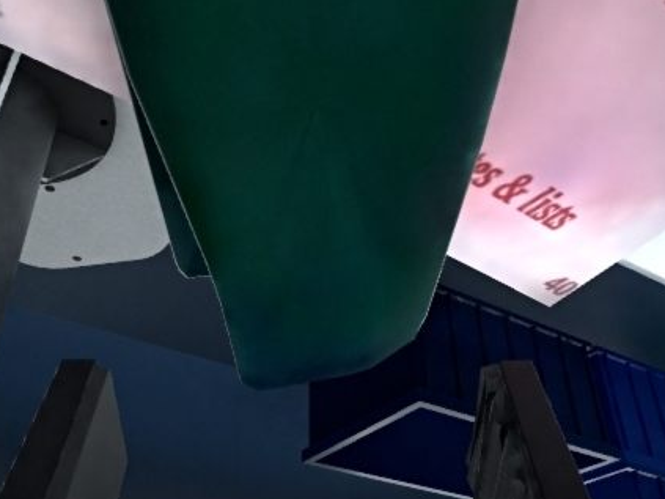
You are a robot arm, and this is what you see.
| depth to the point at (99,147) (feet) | 2.6 |
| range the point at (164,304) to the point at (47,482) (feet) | 5.3 |
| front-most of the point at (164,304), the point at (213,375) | point at (164,304) |
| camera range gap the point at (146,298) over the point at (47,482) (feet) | 5.1 |
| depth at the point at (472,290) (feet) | 5.5 |
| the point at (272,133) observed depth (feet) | 0.5 |
